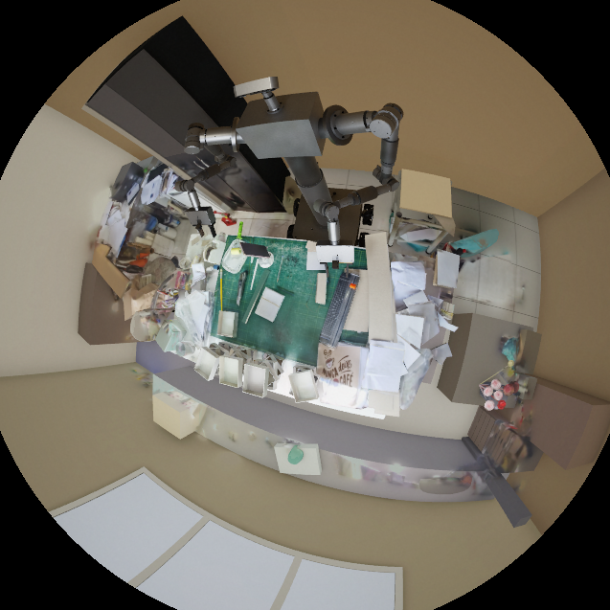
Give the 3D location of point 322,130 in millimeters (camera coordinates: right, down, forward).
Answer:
(63, -643, 666)

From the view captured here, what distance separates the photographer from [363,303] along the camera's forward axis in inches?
40.14

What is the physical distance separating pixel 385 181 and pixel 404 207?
0.43 m

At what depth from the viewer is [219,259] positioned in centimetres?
122.7

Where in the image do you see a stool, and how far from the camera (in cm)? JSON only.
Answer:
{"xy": [408, 191], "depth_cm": 119.2}

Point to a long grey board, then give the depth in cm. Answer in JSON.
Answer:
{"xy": [377, 239], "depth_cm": 100.6}

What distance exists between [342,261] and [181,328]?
1.03 meters

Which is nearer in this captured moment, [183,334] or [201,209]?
[201,209]

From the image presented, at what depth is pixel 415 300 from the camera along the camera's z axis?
0.90 meters

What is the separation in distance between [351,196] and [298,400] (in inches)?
35.40

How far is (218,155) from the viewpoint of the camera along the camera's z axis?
986 mm

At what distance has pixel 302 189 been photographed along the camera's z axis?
112.3 cm

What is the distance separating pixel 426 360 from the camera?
836 millimetres

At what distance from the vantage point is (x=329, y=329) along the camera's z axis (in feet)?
3.43

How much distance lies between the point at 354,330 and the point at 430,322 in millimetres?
346

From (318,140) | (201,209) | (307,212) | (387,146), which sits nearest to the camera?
(387,146)

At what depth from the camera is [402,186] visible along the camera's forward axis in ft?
3.95

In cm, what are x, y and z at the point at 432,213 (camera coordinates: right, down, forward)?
(77.0, -55.6, 115.0)

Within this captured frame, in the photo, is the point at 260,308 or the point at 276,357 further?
the point at 260,308
